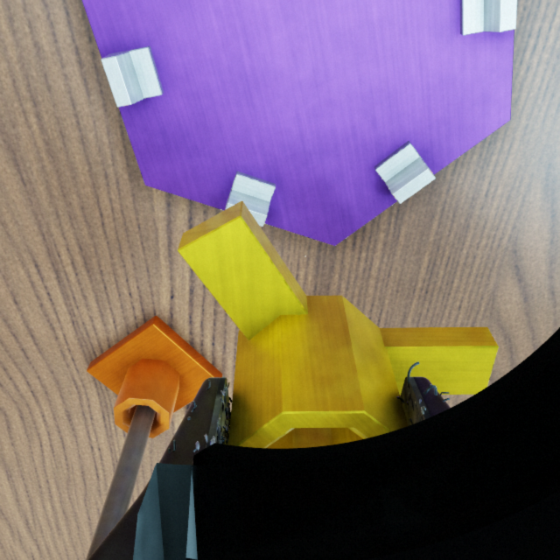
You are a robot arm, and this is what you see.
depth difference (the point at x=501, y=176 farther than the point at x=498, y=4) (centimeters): 6
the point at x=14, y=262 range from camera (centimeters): 25
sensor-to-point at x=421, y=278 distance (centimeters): 25
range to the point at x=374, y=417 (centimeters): 10
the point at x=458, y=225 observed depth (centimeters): 23
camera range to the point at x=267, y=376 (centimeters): 11
